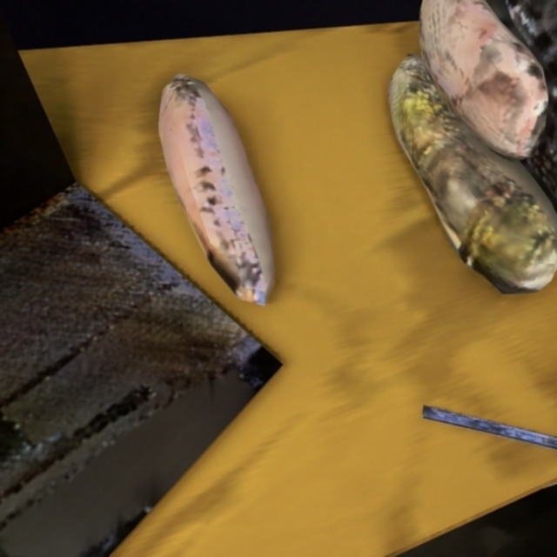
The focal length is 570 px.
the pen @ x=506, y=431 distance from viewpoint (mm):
391
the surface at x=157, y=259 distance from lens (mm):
390
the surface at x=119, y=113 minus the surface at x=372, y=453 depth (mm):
99
